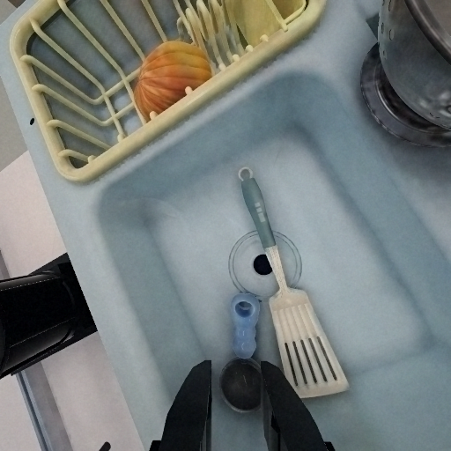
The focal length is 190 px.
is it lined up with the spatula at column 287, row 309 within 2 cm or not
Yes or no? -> no
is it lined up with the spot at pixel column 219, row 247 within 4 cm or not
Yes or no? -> no
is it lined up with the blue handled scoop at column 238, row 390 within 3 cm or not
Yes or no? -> no
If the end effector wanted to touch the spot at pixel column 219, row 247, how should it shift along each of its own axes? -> Move 1.1 cm left, 6.8 cm up and 6.5 cm forward.
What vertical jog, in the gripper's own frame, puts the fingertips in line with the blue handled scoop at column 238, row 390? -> Move 4.9 cm down.
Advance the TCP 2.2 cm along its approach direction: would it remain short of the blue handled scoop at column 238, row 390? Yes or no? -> yes
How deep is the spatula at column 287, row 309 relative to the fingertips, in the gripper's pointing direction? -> 5.0 cm from the fingertips.
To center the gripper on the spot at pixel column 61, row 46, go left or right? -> Easy: left.
